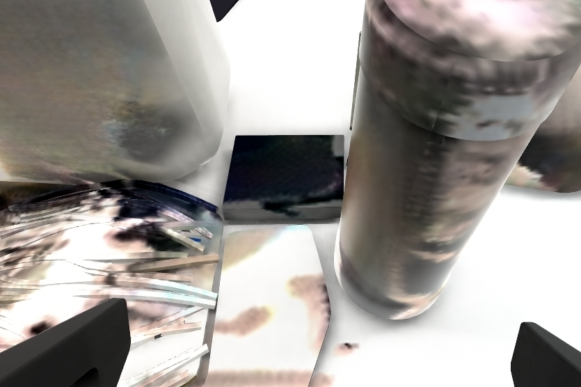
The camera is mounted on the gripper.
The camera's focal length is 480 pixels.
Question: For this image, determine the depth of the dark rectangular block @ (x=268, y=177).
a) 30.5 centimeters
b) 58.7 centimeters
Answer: a

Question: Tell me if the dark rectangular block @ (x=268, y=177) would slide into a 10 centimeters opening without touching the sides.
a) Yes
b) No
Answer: a

